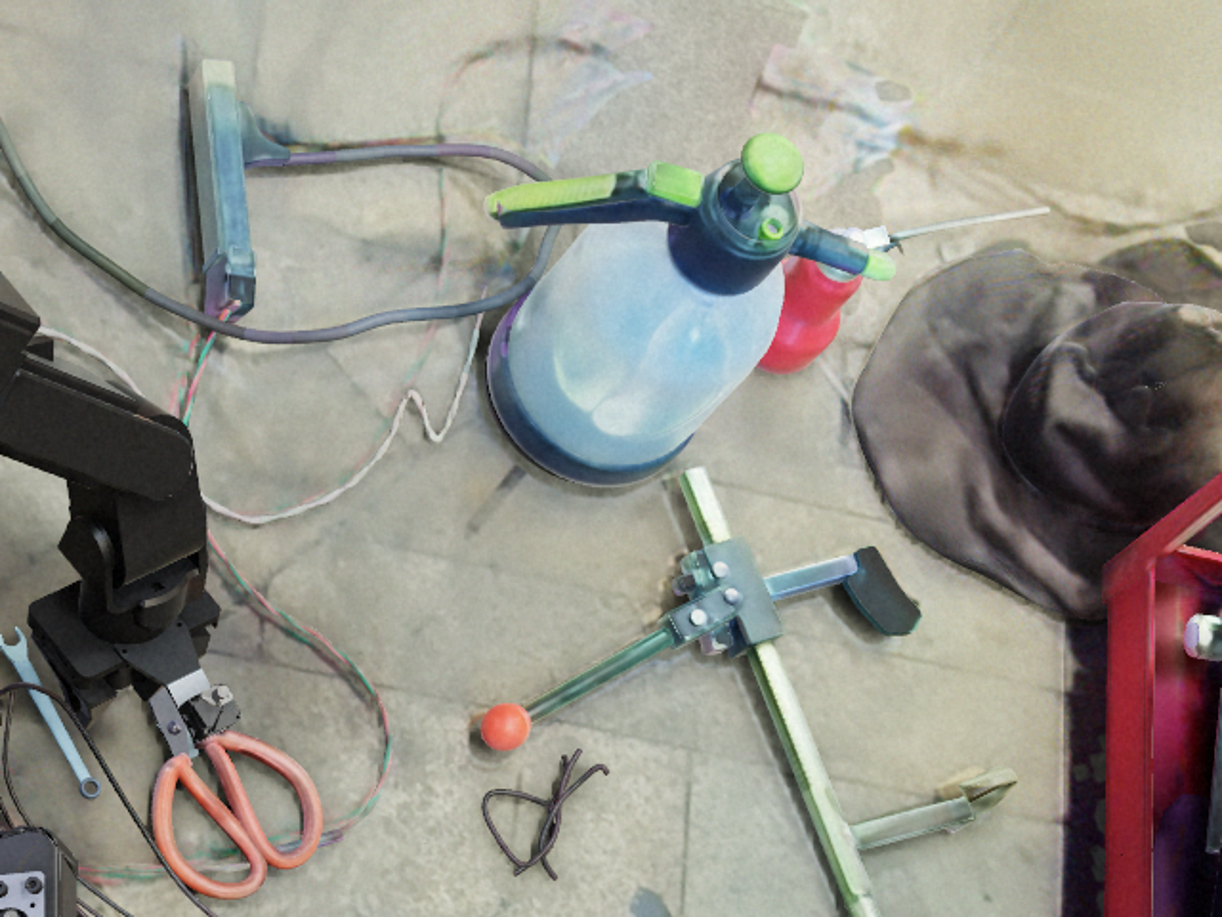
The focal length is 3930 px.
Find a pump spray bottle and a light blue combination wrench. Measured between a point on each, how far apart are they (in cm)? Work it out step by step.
Pump spray bottle: at (636, 379), depth ≈ 256.6 cm
Light blue combination wrench: at (48, 717), depth ≈ 249.2 cm
Difference across the image ≈ 43.1 cm
Depth difference = 256.6 − 249.2 = 7.4 cm
Distance = √(difference across the image² + depth difference²) = √(43.1² + 7.4²) = 43.7 cm
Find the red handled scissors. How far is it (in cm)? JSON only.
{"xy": [165, 707], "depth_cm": 251.7}
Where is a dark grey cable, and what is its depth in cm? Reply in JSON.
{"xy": [256, 335], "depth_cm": 260.6}
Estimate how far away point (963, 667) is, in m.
2.764
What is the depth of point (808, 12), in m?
2.936
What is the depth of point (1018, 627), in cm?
279.5
